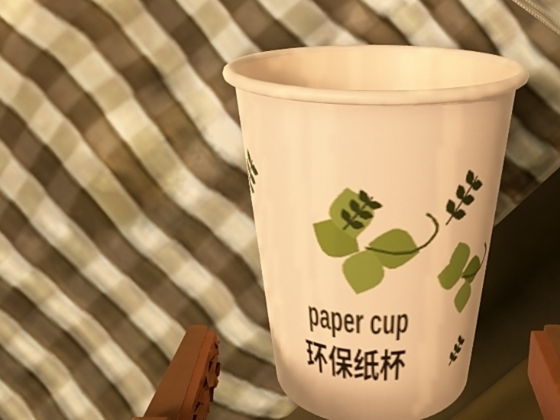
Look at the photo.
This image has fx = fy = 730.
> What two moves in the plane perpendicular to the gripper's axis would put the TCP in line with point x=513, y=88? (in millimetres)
29 millimetres right, 62 millimetres up
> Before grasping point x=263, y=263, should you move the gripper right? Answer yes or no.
no
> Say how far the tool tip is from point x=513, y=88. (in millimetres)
69 millimetres
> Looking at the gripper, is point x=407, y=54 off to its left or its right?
right
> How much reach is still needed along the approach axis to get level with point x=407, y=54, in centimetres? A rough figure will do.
6 centimetres
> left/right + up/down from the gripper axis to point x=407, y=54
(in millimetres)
11 millimetres right, 58 millimetres up
